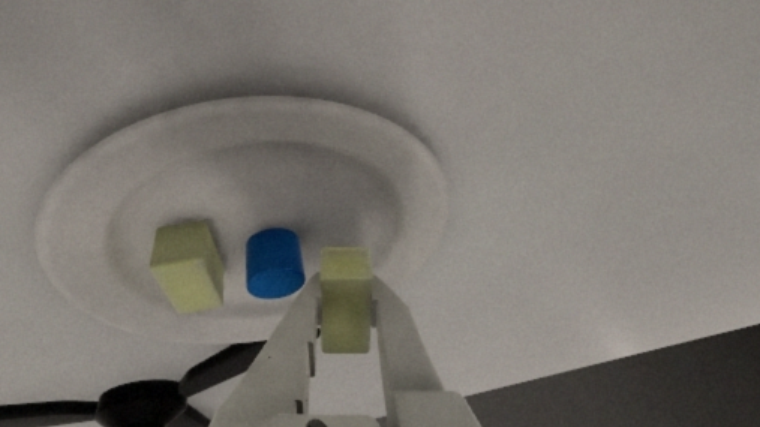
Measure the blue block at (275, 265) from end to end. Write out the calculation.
True size ≈ 3.2 cm
Edges: (275, 228), (275, 297)
Size in the image = 297 - 228 = 69 px
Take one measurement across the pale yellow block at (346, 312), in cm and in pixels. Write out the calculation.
True size ≈ 4.4 cm
Edges: (346, 247), (346, 353)
Size in the image = 353 - 247 = 106 px
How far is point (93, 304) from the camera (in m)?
0.159
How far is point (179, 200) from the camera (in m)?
0.143
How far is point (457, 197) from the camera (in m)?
0.183
